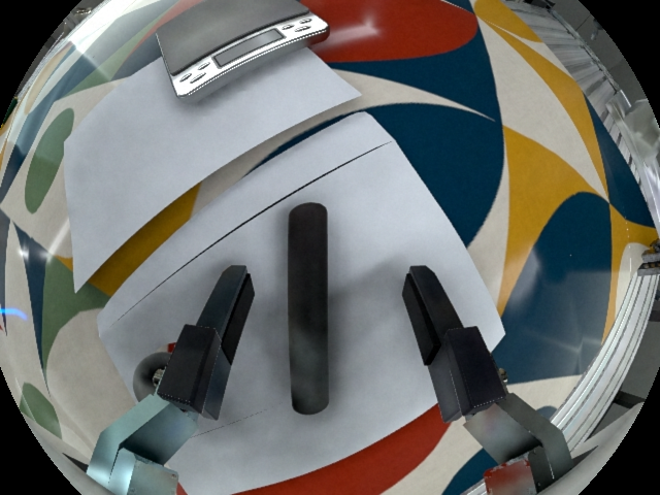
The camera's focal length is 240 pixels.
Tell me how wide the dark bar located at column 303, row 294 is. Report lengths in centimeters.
Roughly 1.5 cm
